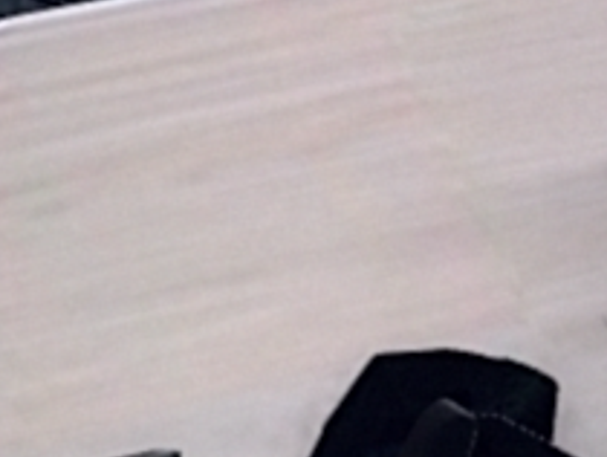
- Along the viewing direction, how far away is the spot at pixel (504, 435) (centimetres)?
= 21.5
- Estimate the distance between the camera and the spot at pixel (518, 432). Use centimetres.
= 21.5
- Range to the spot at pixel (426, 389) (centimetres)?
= 23.7
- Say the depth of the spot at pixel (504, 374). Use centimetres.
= 23.5
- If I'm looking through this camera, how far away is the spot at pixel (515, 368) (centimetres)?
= 23.4
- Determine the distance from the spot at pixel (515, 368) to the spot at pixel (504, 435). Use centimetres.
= 2.5
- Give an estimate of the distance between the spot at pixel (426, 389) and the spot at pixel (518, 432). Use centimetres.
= 3.1
